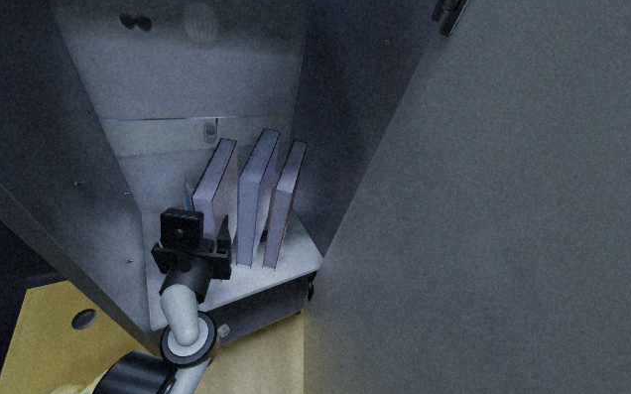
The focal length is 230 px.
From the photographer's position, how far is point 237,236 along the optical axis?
1.377 ft

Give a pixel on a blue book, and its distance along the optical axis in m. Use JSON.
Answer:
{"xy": [253, 227], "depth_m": 0.405}

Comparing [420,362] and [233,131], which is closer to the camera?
[420,362]

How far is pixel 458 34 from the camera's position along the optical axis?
213 mm

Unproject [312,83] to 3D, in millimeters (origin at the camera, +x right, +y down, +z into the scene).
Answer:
(-13, -220, 477)

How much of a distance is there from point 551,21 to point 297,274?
0.490 metres

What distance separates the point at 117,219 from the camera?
337 millimetres

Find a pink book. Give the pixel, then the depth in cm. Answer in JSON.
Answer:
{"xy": [273, 251], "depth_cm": 46.0}

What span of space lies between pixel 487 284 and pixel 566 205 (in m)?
0.057

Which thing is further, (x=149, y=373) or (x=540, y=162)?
(x=149, y=373)

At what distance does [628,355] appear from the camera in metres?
0.088

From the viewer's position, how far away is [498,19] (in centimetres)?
17.6

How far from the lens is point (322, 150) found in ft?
1.588

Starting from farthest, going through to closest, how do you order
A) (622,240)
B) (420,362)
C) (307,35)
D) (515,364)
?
(307,35) > (420,362) > (515,364) > (622,240)

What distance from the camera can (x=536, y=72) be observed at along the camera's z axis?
0.143 meters

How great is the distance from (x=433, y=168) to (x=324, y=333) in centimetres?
36.6

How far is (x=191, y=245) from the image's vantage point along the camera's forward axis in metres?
0.253

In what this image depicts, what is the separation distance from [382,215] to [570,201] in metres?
0.176

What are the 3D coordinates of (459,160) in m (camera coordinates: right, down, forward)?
(0.105, -0.026, 0.184)
